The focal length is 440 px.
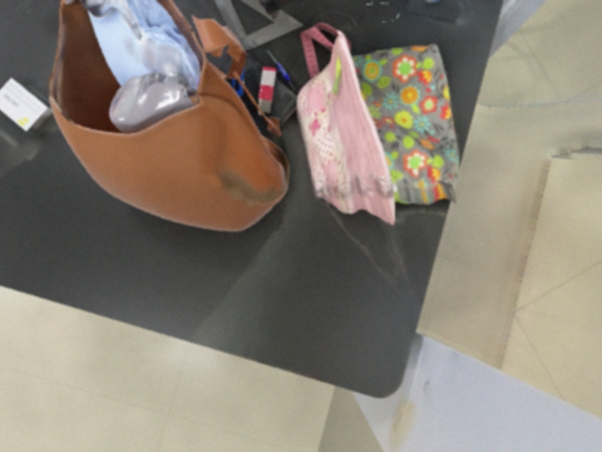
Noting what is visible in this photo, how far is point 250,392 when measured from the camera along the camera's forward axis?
1.63 meters

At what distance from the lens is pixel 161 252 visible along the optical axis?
29.33 inches

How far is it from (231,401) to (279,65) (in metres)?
1.28

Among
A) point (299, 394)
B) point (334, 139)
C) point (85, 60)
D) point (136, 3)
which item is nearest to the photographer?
point (136, 3)

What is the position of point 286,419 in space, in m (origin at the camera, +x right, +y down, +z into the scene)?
(-0.054, 0.716, 1.623)

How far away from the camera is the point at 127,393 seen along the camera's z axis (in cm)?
160.8

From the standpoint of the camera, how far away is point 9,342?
160.6 centimetres

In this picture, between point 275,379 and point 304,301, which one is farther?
point 275,379

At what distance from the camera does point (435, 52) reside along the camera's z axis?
0.74 metres

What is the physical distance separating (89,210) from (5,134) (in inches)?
7.86

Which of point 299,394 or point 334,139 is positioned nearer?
point 334,139

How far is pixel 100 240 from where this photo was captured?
743 mm

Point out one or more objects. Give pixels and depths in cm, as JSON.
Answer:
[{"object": "pink patterned pouch", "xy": [350, 137], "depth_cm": 64.9}, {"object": "brown leather tote bag", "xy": [190, 162], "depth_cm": 54.2}, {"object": "red white lighter", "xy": [267, 98], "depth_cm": 73.5}]

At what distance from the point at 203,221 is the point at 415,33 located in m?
0.51

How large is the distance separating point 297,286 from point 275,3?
44.3cm

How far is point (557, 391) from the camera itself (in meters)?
1.67

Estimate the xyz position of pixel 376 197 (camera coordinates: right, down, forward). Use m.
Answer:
(0.112, -0.042, 0.653)

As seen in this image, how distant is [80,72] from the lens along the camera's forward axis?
59.6 centimetres
